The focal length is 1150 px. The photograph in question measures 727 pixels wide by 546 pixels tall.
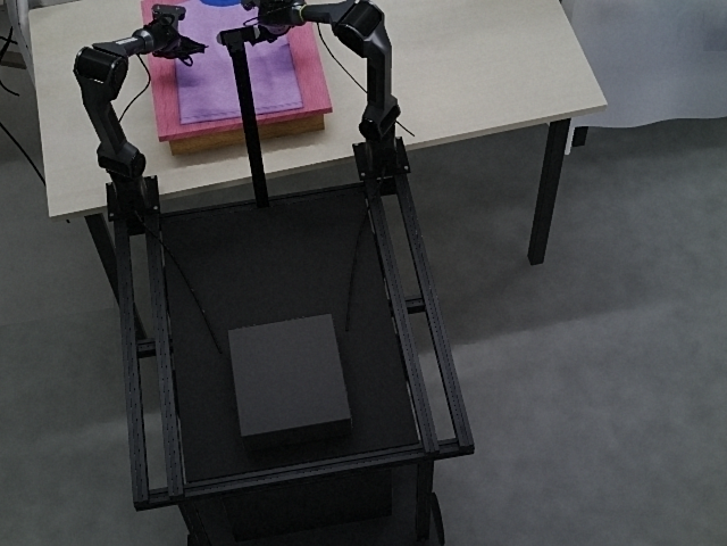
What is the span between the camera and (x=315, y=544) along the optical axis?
279.7 centimetres

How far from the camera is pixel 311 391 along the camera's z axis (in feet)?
7.825

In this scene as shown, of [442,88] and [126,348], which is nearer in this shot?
[126,348]

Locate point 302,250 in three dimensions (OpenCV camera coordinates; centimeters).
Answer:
(-14.1, -5.1, 266.4)

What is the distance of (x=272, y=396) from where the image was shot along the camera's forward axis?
7.813 feet

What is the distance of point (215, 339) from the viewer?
2.532m

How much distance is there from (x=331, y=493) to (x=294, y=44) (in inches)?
43.66

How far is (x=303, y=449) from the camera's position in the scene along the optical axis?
2390mm

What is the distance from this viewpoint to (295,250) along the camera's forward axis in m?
2.665

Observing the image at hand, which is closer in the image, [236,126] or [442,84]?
[236,126]

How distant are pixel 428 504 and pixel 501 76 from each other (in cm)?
109.7

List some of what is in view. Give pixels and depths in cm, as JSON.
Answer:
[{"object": "board", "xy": [177, 142], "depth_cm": 279.4}, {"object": "box", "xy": [295, 367], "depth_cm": 241.7}]

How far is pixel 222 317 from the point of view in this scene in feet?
8.431

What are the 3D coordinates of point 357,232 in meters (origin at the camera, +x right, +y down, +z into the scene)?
(-0.015, -0.094, 2.689)

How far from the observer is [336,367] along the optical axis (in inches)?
95.06

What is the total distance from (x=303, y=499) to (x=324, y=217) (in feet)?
2.159

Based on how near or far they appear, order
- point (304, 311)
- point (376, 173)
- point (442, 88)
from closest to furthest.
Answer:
point (304, 311) → point (376, 173) → point (442, 88)

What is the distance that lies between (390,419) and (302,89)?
2.853 feet
